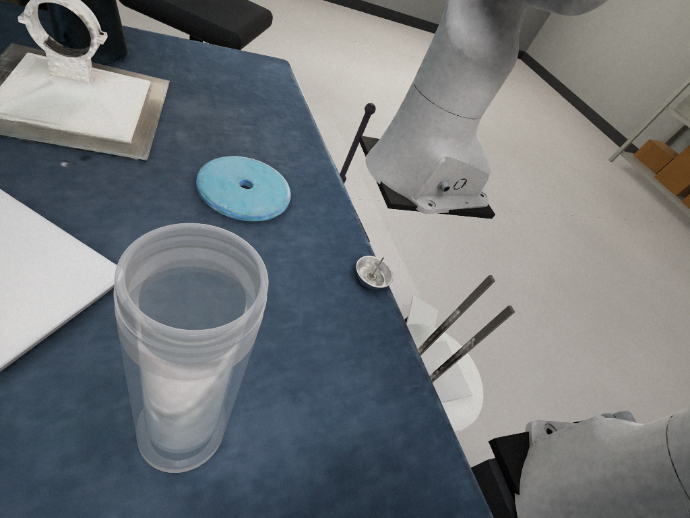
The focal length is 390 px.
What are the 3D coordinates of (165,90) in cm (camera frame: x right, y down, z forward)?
(-26.3, -24.7, 57.6)

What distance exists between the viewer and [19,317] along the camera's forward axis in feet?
0.983

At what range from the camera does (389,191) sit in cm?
59.4

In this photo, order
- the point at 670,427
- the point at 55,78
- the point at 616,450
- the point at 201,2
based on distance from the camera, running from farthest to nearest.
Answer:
the point at 201,2, the point at 55,78, the point at 616,450, the point at 670,427

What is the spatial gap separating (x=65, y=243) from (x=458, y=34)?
0.477 meters

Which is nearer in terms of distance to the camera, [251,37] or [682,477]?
[682,477]

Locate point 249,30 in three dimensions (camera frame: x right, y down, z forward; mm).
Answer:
(-348, -835, 1437)

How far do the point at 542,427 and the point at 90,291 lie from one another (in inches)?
17.59

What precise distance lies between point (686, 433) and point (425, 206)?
0.401 m

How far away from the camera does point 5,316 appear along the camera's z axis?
11.68 inches

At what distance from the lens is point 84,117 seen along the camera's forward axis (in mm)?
467

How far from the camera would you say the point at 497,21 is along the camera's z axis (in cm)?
47.7

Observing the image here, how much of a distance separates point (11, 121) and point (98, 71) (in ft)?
0.515

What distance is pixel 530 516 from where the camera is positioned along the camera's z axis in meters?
0.335

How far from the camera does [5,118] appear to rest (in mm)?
436

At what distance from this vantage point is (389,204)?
1.897 ft

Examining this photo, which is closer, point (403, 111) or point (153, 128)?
point (153, 128)

